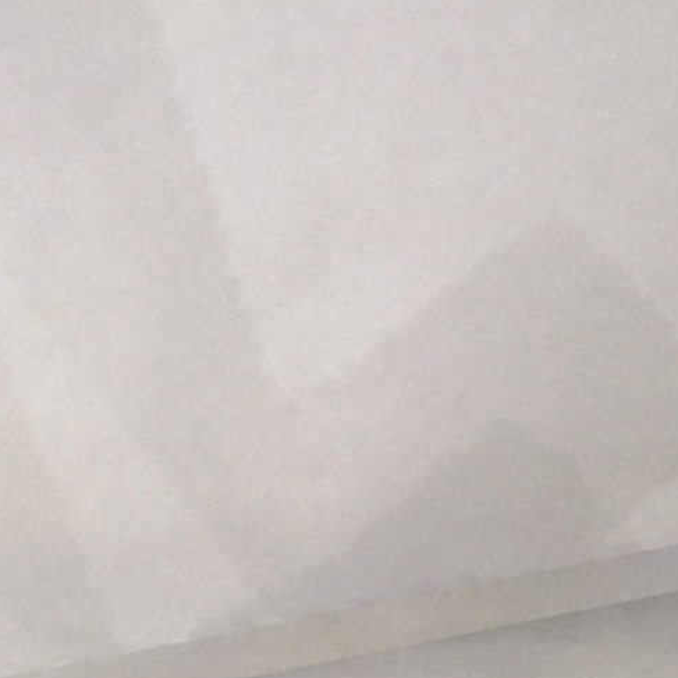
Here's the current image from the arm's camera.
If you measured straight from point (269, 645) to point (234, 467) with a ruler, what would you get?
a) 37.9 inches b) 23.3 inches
b
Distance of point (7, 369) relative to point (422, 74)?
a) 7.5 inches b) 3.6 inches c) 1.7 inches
b
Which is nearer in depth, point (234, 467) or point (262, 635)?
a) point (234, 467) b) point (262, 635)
a
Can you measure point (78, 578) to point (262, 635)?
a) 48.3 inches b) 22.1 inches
b
